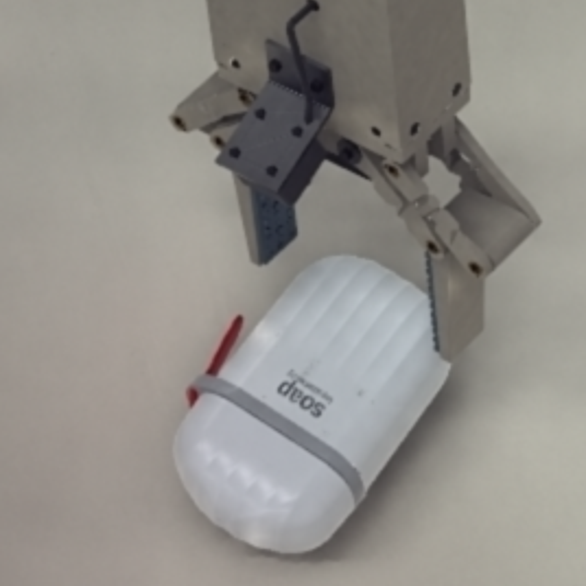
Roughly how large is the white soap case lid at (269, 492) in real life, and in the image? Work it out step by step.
Real size ≈ 6.6 cm
Edge pixels: (177, 431), (332, 534)
Size in the image = √((332 - 177)² + (534 - 431)²) = 186 px
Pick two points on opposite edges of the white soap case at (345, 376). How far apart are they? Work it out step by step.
Real size ≈ 6.5 cm
Edge pixels: (263, 319), (413, 423)
Size in the image = √((413 - 263)² + (423 - 319)²) = 183 px
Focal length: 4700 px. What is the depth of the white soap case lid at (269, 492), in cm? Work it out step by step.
Distance = focal length × real size / size in the image = 4700 × 6.6 / 186 = 166.8 cm
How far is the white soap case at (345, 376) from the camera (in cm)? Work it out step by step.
Distance = focal length × real size / size in the image = 4700 × 6.5 / 183 = 166.9 cm
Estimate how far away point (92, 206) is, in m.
1.74
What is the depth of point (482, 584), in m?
1.69
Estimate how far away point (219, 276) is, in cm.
173.0
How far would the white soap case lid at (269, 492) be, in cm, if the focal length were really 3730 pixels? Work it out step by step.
Distance = focal length × real size / size in the image = 3730 × 6.6 / 186 = 132.4 cm
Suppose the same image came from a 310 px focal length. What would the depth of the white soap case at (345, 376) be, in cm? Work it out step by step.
Distance = focal length × real size / size in the image = 310 × 6.5 / 183 = 11.0 cm
